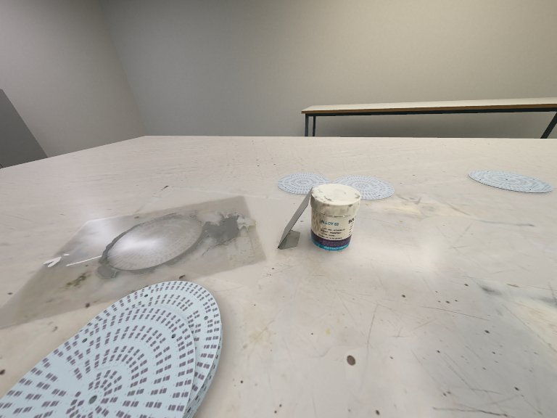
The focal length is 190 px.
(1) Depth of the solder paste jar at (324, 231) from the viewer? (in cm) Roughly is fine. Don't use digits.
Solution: twenty-five centimetres
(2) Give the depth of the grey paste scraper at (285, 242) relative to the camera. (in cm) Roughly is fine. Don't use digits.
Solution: twenty-eight centimetres
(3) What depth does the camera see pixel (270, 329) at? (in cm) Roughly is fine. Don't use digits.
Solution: eighteen centimetres
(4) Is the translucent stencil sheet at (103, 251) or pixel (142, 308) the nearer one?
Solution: pixel (142, 308)
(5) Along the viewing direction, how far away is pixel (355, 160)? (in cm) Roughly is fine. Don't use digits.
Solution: sixty centimetres
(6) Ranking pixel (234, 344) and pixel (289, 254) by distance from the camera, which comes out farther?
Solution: pixel (289, 254)
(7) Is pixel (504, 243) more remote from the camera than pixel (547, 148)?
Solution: no
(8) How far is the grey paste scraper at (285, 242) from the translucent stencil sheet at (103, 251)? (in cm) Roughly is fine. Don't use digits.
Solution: twenty-seven centimetres
